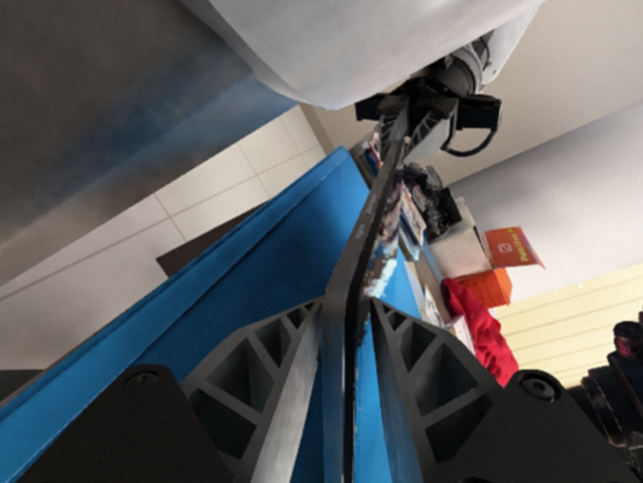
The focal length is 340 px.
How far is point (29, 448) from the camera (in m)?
0.09
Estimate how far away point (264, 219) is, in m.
0.23
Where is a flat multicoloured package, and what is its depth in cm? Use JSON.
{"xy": [408, 211], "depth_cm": 51.9}
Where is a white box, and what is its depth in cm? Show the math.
Pixel: (465, 257)
Endpoints: (430, 250), (475, 233)
Span in the image = sqrt((475 - 430)^2 + (250 - 233)^2) = 48 px
Real span: about 9.5 cm
Depth = focal length * real span / span in the image = 340 * 9.5 / 48 = 67.3 cm
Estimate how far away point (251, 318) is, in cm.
18.2
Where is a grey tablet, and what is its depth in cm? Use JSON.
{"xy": [333, 438], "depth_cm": 10.3}
